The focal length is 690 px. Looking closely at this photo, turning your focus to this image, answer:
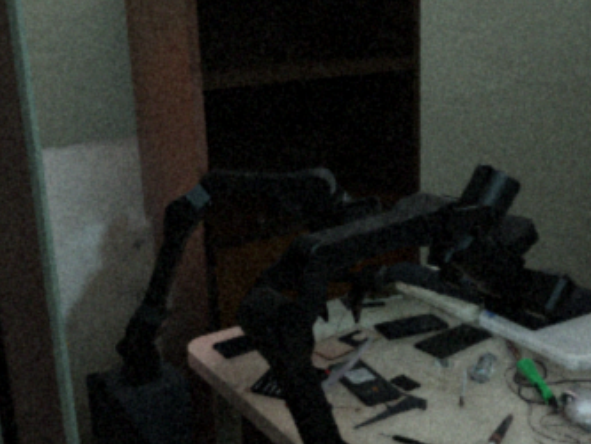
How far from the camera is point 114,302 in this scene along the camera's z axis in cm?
195.5

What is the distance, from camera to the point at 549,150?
2822 millimetres

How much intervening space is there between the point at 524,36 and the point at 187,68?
157.8 centimetres

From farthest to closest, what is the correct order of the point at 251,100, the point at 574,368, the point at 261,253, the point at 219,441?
the point at 251,100, the point at 261,253, the point at 219,441, the point at 574,368

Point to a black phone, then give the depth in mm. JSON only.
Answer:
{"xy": [437, 347], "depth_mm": 1469}

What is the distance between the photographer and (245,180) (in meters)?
1.204

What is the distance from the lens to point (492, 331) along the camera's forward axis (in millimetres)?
1514

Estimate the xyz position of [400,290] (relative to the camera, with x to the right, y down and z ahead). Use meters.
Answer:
(0.258, 0.169, 1.757)

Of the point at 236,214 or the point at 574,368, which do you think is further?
the point at 236,214

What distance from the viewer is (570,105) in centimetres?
283.6

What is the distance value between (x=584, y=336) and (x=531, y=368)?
164 millimetres

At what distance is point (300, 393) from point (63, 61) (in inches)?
49.98

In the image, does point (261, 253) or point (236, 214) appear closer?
point (261, 253)

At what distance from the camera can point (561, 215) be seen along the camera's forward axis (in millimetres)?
2949

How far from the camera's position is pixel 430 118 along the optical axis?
8.031 ft

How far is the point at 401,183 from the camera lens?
1977 millimetres

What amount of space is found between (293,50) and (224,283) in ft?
2.621

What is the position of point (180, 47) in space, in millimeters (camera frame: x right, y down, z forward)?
(-260, -394, 1533)
